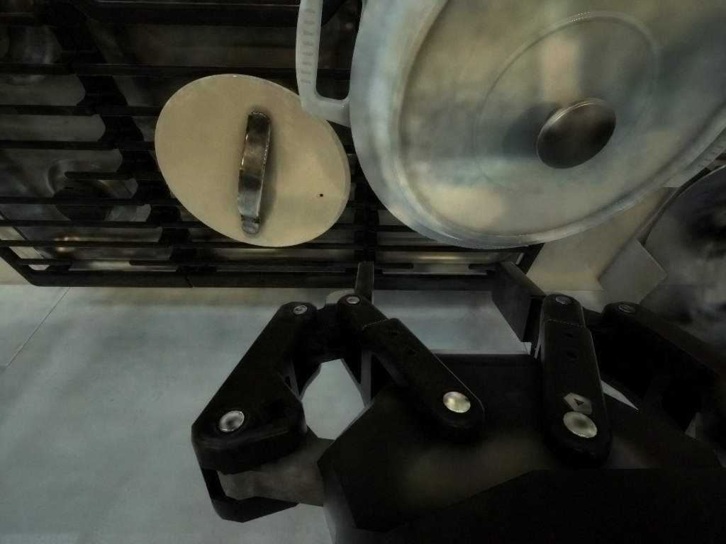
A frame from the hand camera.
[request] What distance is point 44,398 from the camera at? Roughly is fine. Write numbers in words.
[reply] Forty-four centimetres
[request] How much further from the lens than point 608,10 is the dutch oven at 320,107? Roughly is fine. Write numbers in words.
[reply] Six centimetres
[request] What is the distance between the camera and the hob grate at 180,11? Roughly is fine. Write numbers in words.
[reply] Twenty-six centimetres
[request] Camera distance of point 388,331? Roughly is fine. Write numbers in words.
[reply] Nine centimetres
